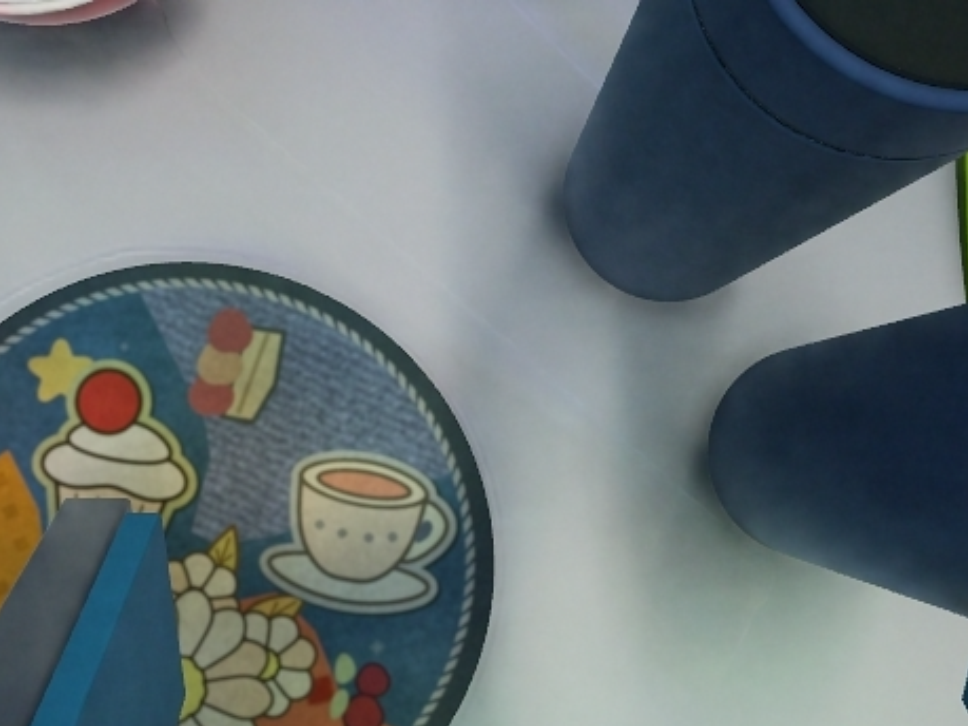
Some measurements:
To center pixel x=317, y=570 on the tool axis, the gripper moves 5.4 centimeters to the left and 14.4 centimeters down.
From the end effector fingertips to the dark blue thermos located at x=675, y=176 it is 14.1 centimeters.
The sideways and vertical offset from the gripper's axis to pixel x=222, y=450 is 8.2 centimeters to the left and 11.3 centimeters down.
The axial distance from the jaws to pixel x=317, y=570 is 20.8 centimeters.
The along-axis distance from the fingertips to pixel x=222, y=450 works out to 22.5 centimeters.
